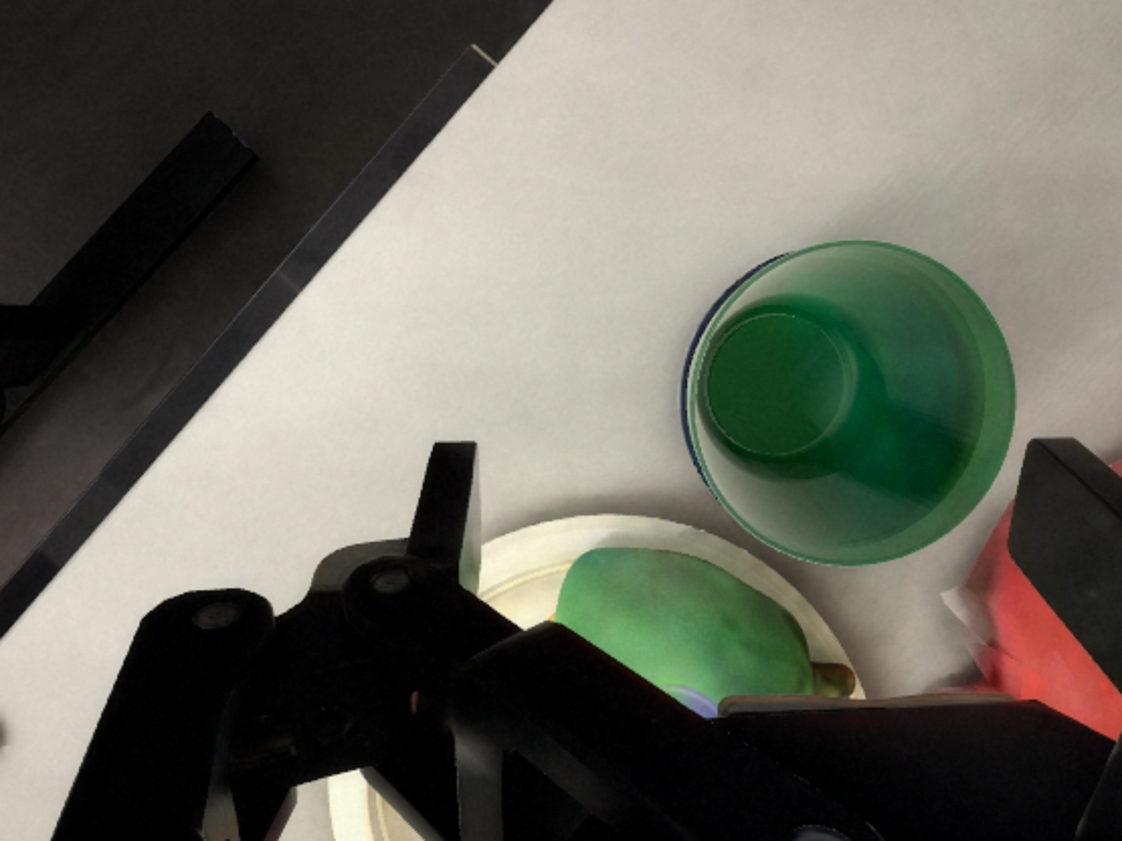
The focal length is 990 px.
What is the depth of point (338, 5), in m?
1.168
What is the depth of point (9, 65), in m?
1.171
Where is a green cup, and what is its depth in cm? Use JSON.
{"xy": [898, 421], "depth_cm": 28.9}
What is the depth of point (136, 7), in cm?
116.6
